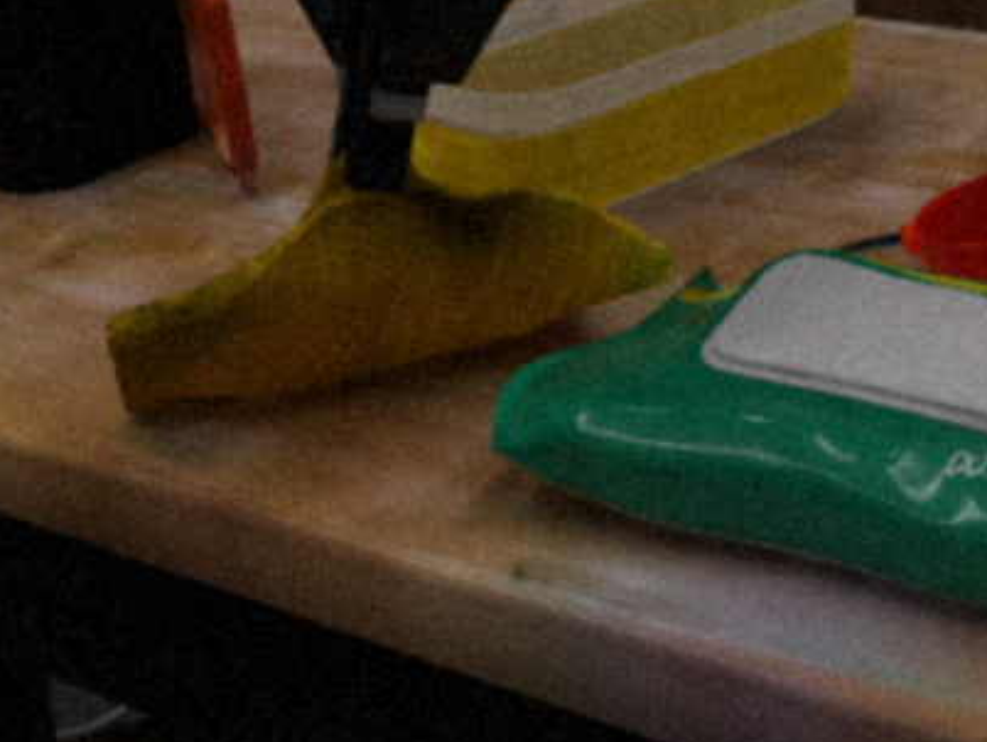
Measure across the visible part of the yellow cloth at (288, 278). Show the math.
Real size ≈ 17.6 cm
Edge pixels: (108, 323), (591, 204)
Size in the image = √((591 - 108)² + (323 - 204)²) = 497 px
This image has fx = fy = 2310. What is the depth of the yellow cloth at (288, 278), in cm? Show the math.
Distance = focal length · real size / size in the image = 2310 · 17.6 / 497 = 81.8 cm
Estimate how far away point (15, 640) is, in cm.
91.9
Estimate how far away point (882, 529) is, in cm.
69.2
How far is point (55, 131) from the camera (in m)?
1.10
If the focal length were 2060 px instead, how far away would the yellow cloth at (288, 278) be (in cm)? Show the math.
Distance = focal length · real size / size in the image = 2060 · 17.6 / 497 = 72.9 cm
